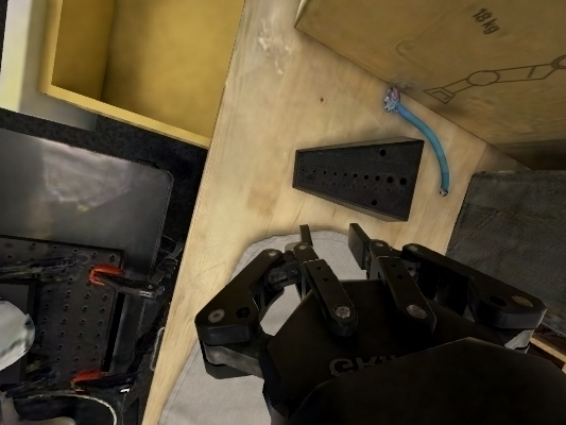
the black wedge block at <326, 173> depth:
29.5 cm
distance camera to the blue cord at <434, 141>:
33.7 cm
distance camera to point <20, 104>:
27.1 cm
point-to-point distance point <118, 193>–the black wedge block at <326, 173>:
35.3 cm
camera range to point <255, 44>:
26.2 cm
front-most of point <293, 223>, point <168, 177>:
Point <293, 223>
point <496, 155> range from camera:
39.1 cm
point <15, 339> z-depth:
32.6 cm
